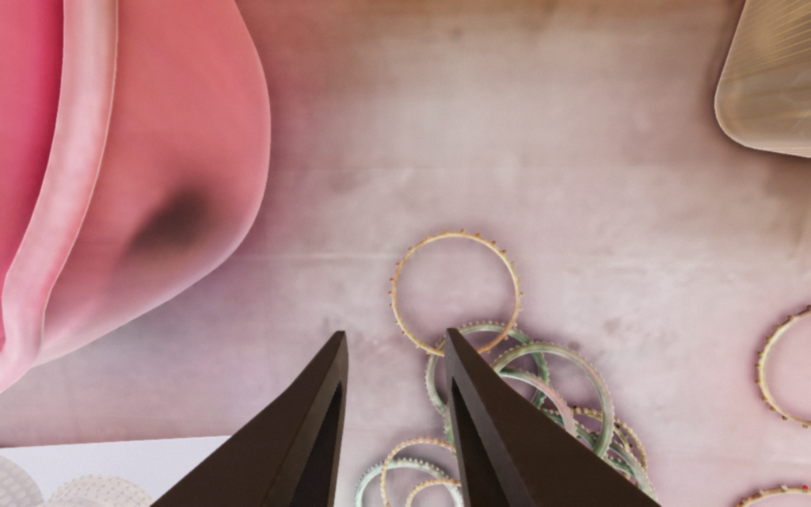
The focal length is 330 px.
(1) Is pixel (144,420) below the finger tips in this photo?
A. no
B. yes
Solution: B. yes
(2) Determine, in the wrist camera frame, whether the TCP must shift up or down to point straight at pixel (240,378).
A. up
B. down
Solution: B. down
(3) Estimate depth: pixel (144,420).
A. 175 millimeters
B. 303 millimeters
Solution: A. 175 millimeters
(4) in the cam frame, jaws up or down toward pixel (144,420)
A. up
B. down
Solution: B. down
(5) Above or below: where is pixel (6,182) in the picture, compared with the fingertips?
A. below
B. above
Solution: B. above
